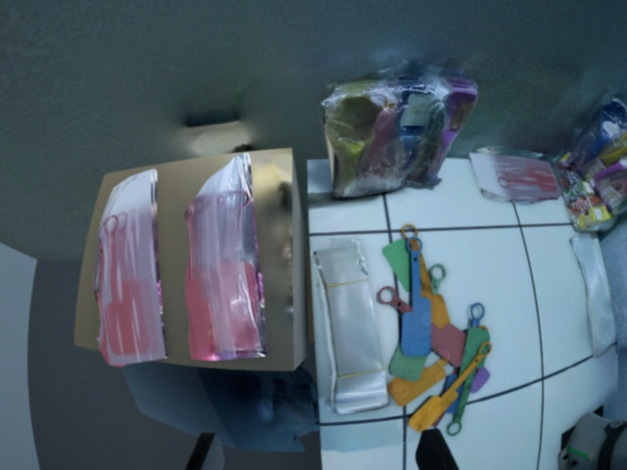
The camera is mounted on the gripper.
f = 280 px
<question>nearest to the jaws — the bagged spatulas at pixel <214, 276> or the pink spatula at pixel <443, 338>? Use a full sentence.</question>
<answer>Between the bagged spatulas at pixel <214, 276> and the pink spatula at pixel <443, 338>, the end effector is closest to the bagged spatulas.</answer>
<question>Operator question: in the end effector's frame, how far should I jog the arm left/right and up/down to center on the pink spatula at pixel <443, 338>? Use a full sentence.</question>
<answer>In gripper coordinates, pointing the fingers straight at the pink spatula at pixel <443, 338> calls for a shift of 223mm to the right and 124mm down.</answer>
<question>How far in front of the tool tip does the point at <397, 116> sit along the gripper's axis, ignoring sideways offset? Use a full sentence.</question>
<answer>The remaining forward travel before the fingers are even with the point at <397, 116> is 286mm.</answer>
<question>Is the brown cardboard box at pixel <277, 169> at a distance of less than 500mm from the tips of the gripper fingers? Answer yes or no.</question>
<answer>Yes.</answer>
